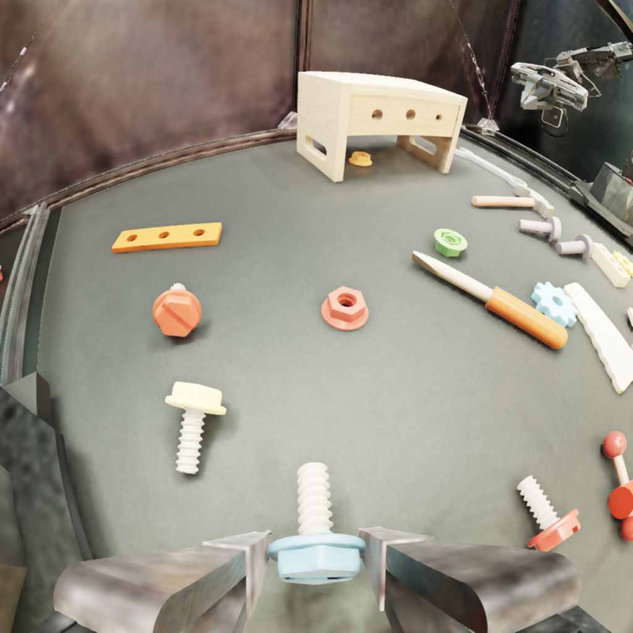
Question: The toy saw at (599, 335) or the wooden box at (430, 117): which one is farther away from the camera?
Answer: I'd go with the wooden box.

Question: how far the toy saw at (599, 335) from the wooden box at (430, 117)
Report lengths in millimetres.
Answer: Estimated: 331 millimetres.

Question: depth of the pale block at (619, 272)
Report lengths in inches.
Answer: Looks like 10.8 inches.

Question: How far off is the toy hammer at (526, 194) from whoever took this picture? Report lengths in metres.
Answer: It's 0.396 metres away.

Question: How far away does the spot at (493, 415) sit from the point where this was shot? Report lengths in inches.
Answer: The spot at (493, 415) sits about 6.9 inches away.

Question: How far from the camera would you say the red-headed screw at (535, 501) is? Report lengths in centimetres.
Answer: 12.4 centimetres.

